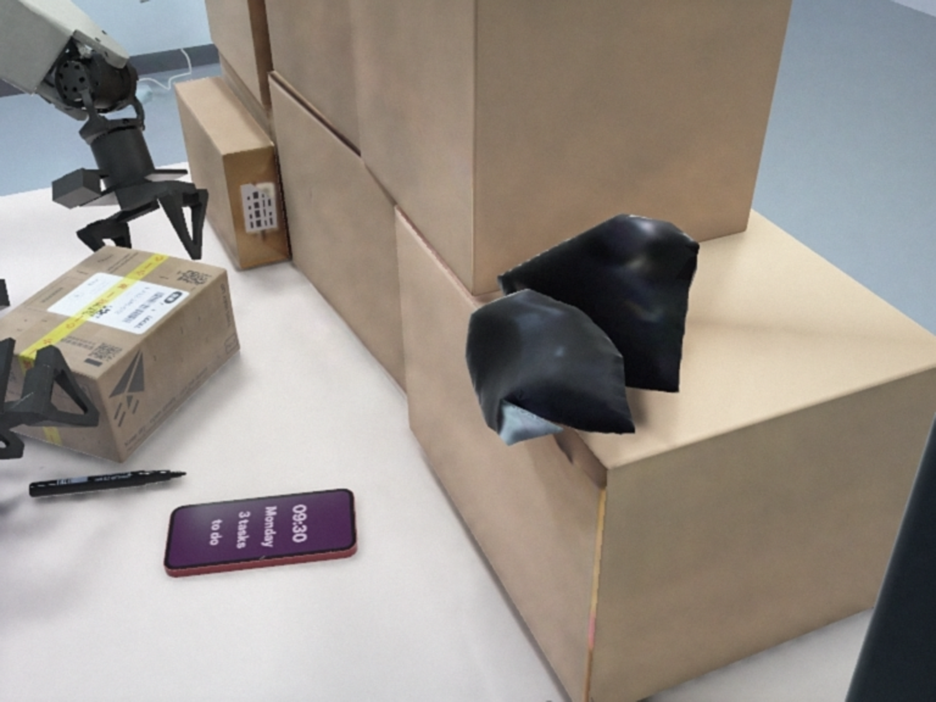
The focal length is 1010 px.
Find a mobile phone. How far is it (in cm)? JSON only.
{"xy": [302, 516], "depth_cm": 85.4}
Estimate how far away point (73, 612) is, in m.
0.785
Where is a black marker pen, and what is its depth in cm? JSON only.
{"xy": [38, 486], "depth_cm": 88.2}
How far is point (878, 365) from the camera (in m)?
0.632
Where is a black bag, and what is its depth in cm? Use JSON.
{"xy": [589, 305], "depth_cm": 61.5}
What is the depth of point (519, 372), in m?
0.578
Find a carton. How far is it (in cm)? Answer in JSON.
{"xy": [228, 148], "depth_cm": 112.9}
